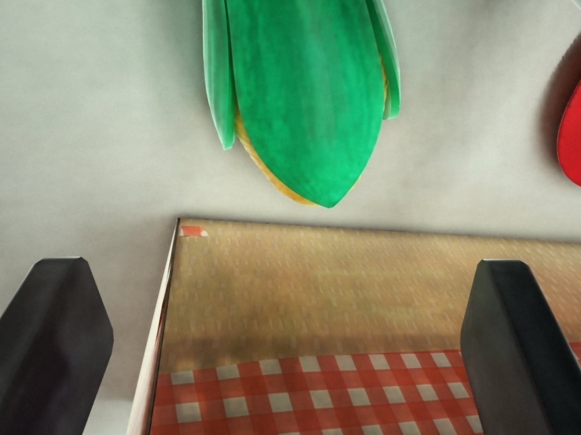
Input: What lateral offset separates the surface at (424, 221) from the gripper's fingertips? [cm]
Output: 5.2 cm right
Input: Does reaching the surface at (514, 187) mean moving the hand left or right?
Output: right
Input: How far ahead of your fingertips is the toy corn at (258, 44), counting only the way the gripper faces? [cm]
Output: 2.9 cm
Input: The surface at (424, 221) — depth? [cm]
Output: 21.0 cm
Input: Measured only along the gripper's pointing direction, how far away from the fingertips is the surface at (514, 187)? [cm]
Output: 10.9 cm
